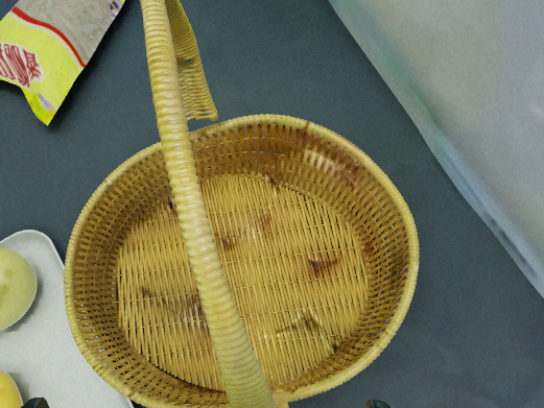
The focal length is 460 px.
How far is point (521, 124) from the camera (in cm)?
32.4
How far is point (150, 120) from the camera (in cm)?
49.3
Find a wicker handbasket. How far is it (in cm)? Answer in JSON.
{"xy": [233, 348], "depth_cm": 16.1}
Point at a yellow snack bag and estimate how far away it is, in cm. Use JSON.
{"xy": [34, 53], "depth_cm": 47.5}
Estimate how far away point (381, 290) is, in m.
0.370
